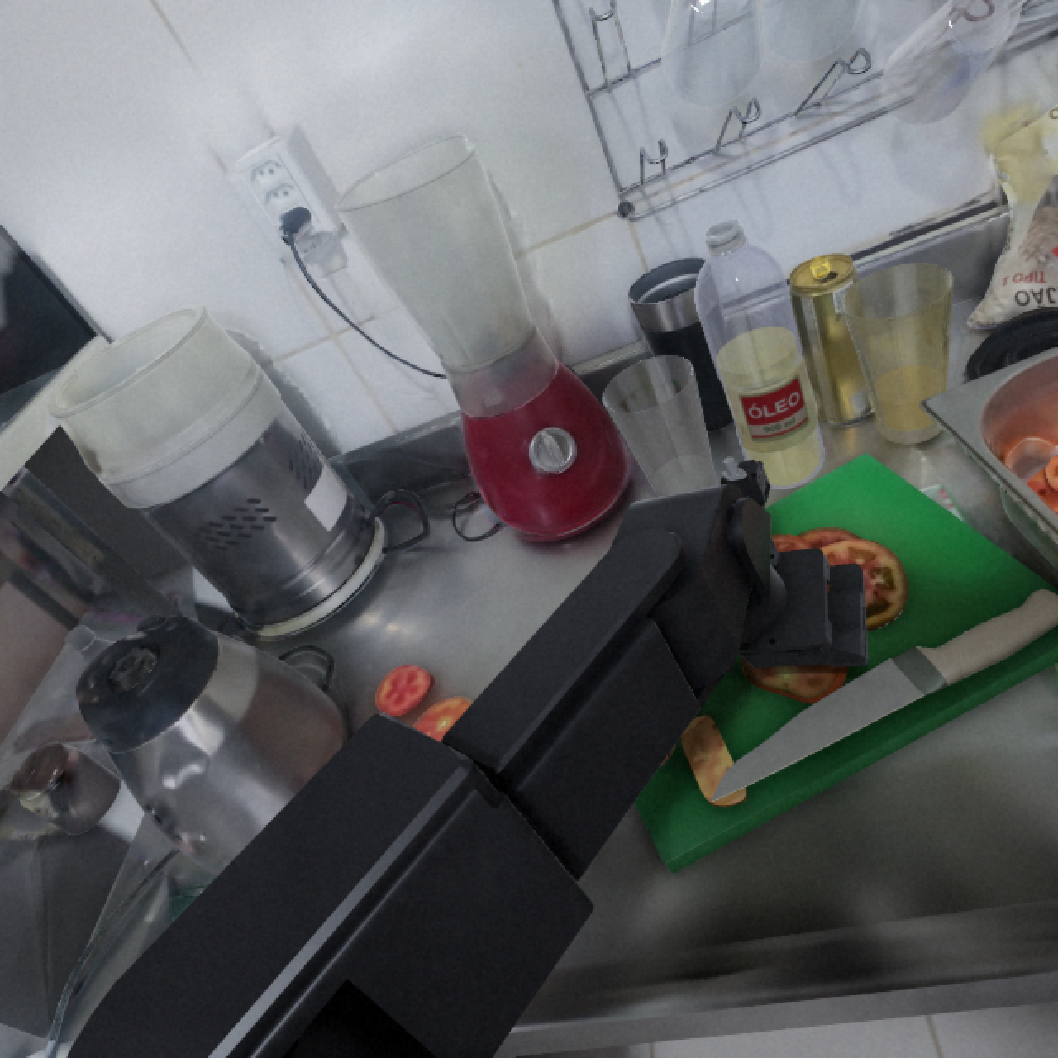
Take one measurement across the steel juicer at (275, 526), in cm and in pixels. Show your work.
Physical size ≈ 18.6 cm
Edges: (209, 581), (338, 475)
Size in the image = sqrt((338 - 209)^2 + (581 - 475)^2) = 167 px
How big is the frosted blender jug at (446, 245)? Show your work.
Physical size ≈ 26.0 cm
Edges: (393, 159), (538, 394)
Size in the image = sqrt((538 - 393)^2 + (394 - 159)^2) = 276 px
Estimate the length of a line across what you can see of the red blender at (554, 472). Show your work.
Physical size ≈ 13.8 cm
Edges: (521, 406), (581, 525)
Size in the image = sqrt((581 - 521)^2 + (525 - 406)^2) = 133 px
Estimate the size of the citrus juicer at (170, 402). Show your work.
Physical size ≈ 18.9 cm
Edges: (86, 466), (243, 348)
Size in the image = sqrt((243 - 86)^2 + (466 - 348)^2) = 196 px
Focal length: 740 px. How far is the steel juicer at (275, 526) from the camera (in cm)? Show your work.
Distance from the camera = focal length * physical size / size in the image = 740 * 18.6 / 167 = 82.4 cm
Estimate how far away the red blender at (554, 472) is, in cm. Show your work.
Distance from the camera = focal length * physical size / size in the image = 740 * 13.8 / 133 = 76.8 cm
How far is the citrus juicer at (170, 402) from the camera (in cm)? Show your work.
Distance from the camera = focal length * physical size / size in the image = 740 * 18.9 / 196 = 71.4 cm
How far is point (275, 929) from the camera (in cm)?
24.8
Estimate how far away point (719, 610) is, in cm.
36.5
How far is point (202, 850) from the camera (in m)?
0.61
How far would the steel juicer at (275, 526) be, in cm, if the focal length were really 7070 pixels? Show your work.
Distance from the camera = focal length * physical size / size in the image = 7070 * 18.6 / 167 = 787.4 cm
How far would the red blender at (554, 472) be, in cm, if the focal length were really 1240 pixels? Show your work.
Distance from the camera = focal length * physical size / size in the image = 1240 * 13.8 / 133 = 128.7 cm
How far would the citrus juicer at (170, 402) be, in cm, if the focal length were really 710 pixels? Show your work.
Distance from the camera = focal length * physical size / size in the image = 710 * 18.9 / 196 = 68.5 cm
